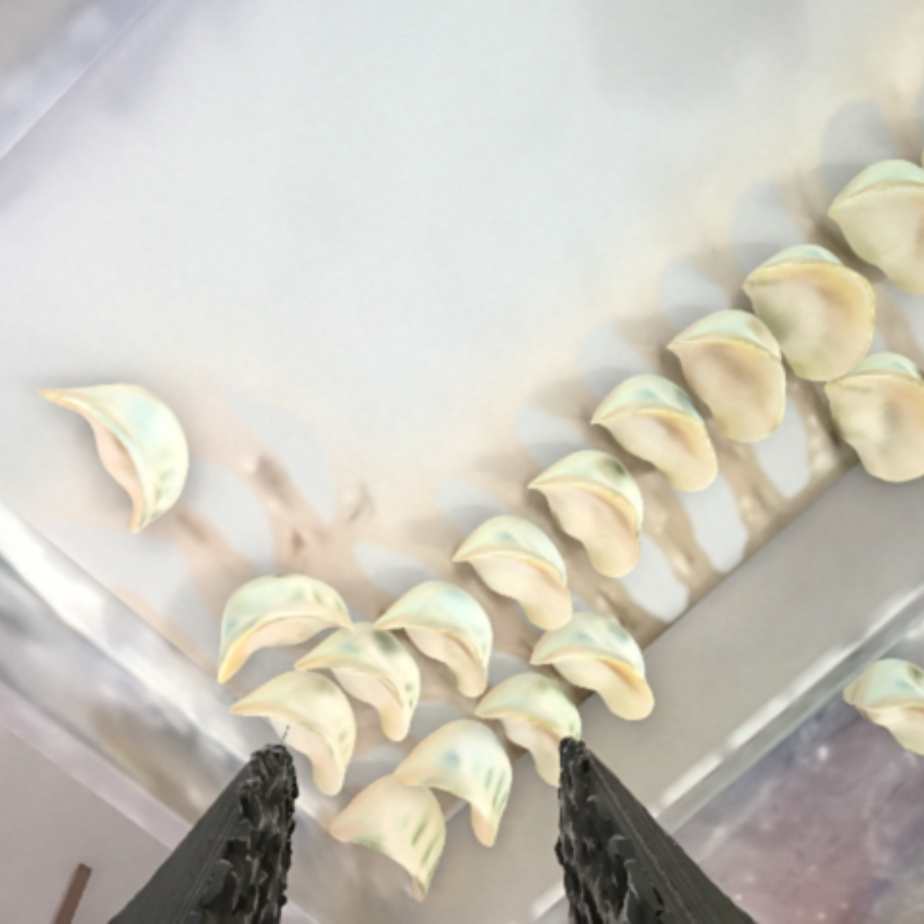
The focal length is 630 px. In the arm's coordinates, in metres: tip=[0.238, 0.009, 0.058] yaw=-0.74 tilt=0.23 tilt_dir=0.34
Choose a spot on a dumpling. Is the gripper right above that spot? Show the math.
Dumpling: pixel (122, 428)
Where the gripper would land: (376, 512)
Gap right in the image ≈ -0.080 m
Gap up in the image ≈ 0.040 m
Image right, in the arm's axes = (cos(yaw), sin(yaw)) = (cos(-0.74), sin(-0.74)) = (0.738, -0.674)
Image up, in the arm's axes = (-sin(yaw), cos(yaw)) = (0.674, 0.738)
Move = gap right * image right + gap up * image up = -0.080 * (0.738, -0.674) + 0.040 * (0.674, 0.738) = (-0.032, 0.083) m
Target = tip + move = (0.238, 0.009) + (-0.032, 0.083) = (0.206, 0.092) m
Distance to move = sqrt((-0.032)^2 + 0.083^2) = 0.089 m
Lined up (within 0.02 m)? 0.089 >= 0.02, so no
